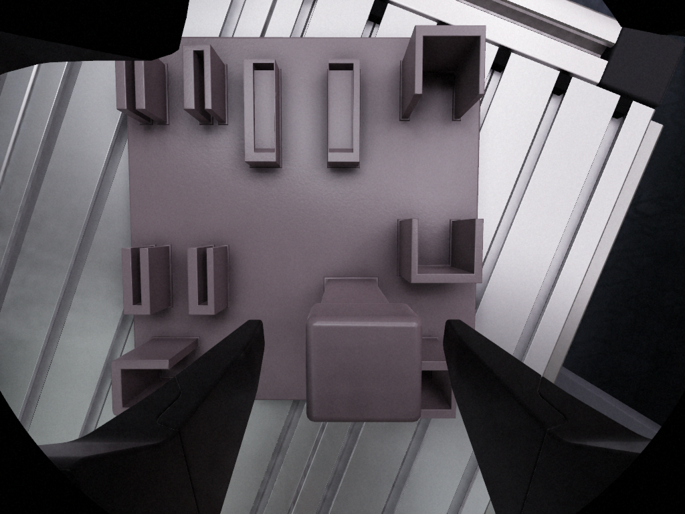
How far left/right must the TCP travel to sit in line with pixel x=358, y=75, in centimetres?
right 0.5
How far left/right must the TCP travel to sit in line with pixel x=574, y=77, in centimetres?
right 13.8
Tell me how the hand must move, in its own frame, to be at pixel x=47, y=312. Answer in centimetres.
left 18.9, down 6.0, forward 10.5
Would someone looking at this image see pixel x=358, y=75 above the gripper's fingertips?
yes
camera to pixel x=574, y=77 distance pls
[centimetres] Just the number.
23.6
